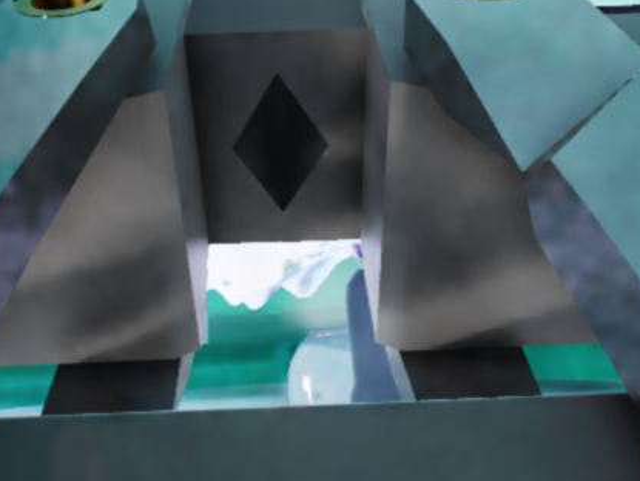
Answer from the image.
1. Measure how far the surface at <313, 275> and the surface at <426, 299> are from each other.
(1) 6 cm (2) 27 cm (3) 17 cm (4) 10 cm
(2)
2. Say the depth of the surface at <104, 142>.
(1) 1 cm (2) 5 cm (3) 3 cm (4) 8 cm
(2)
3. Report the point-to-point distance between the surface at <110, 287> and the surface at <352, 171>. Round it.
2 cm
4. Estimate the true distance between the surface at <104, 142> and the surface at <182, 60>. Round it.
1 cm
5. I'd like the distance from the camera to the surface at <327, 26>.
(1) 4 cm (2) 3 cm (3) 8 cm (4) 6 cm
(4)
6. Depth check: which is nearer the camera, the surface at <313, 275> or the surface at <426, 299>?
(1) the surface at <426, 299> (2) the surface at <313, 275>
(1)
